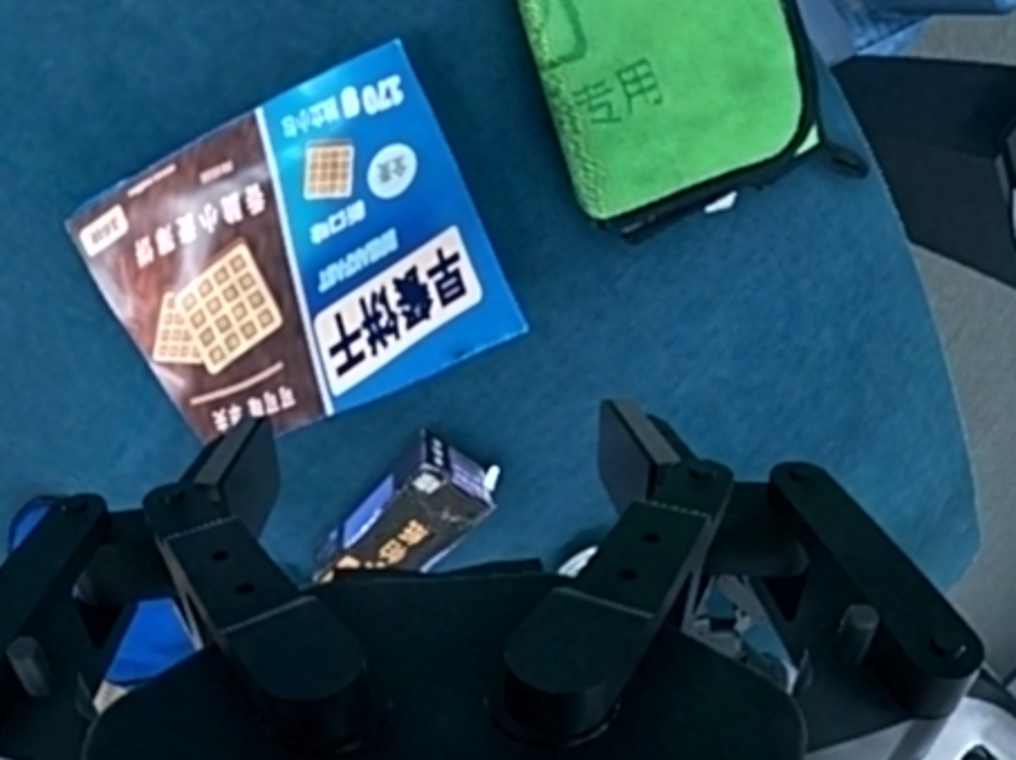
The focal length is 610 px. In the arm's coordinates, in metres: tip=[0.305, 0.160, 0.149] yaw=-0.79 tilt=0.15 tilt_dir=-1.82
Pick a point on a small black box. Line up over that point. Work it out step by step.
Small black box: pixel (418, 498)
Where the gripper would land: (412, 292)
Offset right in the image ≈ -0.003 m
Offset up in the image ≈ -0.121 m
Image right, in the arm's axes = (cos(yaw), sin(yaw)) = (cos(-0.79), sin(-0.79)) = (0.704, -0.710)
Image up, in the arm's axes = (-sin(yaw), cos(yaw)) = (0.710, 0.704)
Move = offset right × image right + offset up × image up = -0.003 × (0.704, -0.710) + (-0.121) × (0.710, 0.704) = (-0.088, -0.083) m
Goal = tip + move = (0.305, 0.160) + (-0.088, -0.083) = (0.217, 0.077) m
Length of the move = √((-0.088)² + (-0.083)²) = 0.121 m
Lined up before moving (within 0.02 m)? 0.121 ≥ 0.02, so no
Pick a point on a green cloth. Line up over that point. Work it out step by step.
Green cloth: pixel (682, 61)
Where the gripper would land: (412, 292)
Offset right in the image ≈ 0.132 m
Offset up in the image ≈ 0.095 m
Image right, in the arm's axes = (cos(yaw), sin(yaw)) = (cos(-0.79), sin(-0.79)) = (0.704, -0.710)
Image up, in the arm's axes = (-sin(yaw), cos(yaw)) = (0.710, 0.704)
Move = offset right × image right + offset up × image up = 0.132 × (0.704, -0.710) + 0.095 × (0.710, 0.704) = (0.160, -0.027) m
Goal = tip + move = (0.305, 0.160) + (0.160, -0.027) = (0.465, 0.133) m
Length of the move = √(0.160² + (-0.027)²) = 0.162 m
Lined up before moving (within 0.02 m)? 0.162 ≥ 0.02, so no
